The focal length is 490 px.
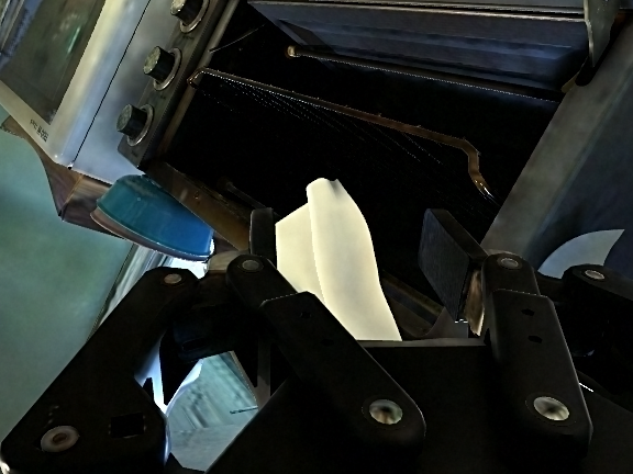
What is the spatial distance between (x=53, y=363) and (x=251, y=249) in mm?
1422

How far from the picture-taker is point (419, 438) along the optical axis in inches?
2.78

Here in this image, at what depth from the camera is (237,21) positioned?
0.447 metres

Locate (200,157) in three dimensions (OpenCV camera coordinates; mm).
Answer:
(-114, -78, 476)

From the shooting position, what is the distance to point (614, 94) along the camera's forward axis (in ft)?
0.671

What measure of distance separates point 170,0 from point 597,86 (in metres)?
0.483

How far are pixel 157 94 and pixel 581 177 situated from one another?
0.385 meters

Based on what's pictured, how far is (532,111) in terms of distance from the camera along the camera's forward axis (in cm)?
37.7

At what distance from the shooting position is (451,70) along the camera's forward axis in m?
0.377

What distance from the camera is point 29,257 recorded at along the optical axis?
116.5cm

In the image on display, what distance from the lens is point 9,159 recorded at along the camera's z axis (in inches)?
41.63

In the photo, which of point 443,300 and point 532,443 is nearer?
point 532,443

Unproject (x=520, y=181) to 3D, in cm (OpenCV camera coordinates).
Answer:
(8.8, -2.4, 21.9)

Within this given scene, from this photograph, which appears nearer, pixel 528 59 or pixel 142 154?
pixel 528 59

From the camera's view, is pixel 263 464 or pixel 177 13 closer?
pixel 263 464

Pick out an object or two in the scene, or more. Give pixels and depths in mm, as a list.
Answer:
- oven rack (398,125): 255 mm

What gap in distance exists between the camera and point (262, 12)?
0.451 m

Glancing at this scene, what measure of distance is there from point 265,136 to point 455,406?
45.4cm
